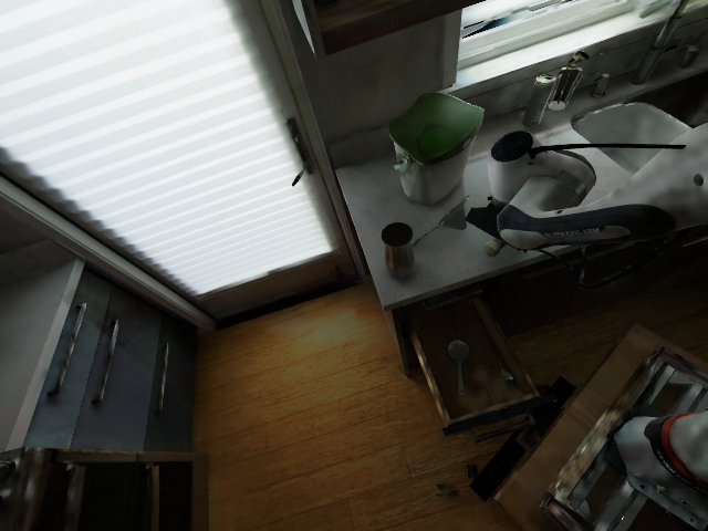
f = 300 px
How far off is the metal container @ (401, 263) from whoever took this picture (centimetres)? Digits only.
77
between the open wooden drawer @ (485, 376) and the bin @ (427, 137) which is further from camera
open wooden drawer
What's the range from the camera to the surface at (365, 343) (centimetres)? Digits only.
170
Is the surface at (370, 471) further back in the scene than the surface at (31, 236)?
Yes
